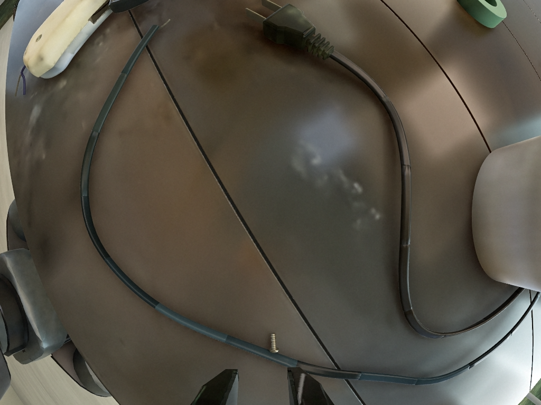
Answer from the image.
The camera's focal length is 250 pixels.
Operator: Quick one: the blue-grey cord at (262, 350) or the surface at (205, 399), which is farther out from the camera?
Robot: the blue-grey cord at (262, 350)
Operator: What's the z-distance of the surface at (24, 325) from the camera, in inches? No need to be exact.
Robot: 6 inches
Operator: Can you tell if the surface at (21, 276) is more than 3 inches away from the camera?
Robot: yes
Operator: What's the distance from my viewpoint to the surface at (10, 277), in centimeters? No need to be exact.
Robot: 15 centimeters
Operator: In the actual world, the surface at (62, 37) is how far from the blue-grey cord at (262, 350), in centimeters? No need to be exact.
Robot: 22 centimeters
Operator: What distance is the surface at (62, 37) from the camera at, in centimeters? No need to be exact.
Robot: 9 centimeters
